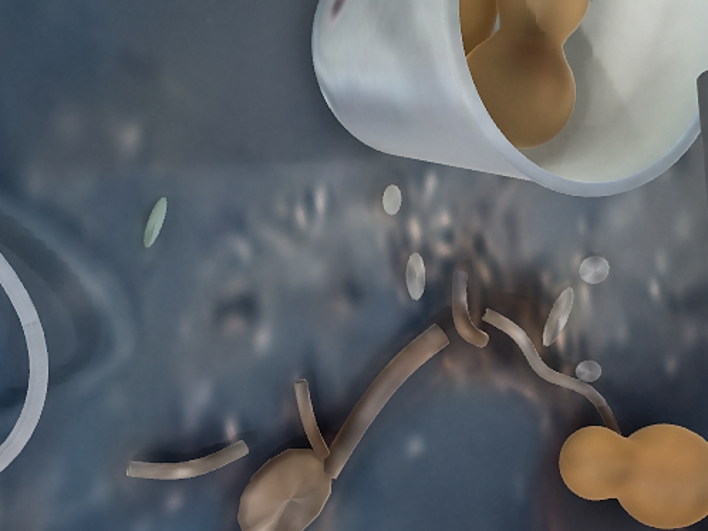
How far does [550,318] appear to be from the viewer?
31.7 cm

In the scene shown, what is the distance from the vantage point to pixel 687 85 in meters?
0.245

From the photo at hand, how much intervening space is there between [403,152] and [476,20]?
36 millimetres

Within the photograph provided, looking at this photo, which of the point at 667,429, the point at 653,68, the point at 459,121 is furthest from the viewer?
the point at 667,429

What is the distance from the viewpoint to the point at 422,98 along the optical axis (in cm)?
23.1

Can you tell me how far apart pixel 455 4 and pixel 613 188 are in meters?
0.051

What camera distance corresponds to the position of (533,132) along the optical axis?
254 mm

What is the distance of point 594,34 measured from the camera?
10.64 inches

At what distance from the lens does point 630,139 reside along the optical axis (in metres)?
0.248

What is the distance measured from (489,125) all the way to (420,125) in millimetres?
31

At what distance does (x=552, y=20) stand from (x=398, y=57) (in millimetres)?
42

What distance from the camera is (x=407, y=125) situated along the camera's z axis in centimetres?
24.8

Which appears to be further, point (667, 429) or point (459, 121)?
point (667, 429)

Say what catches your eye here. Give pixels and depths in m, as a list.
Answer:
- dried brown plant [276,499]: 0.277 m

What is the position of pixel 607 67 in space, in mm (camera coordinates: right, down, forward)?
(60, -47, 266)

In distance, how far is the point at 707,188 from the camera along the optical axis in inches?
5.21

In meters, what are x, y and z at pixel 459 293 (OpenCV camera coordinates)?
(0.028, 0.007, 0.298)

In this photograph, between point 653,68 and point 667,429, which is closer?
point 653,68
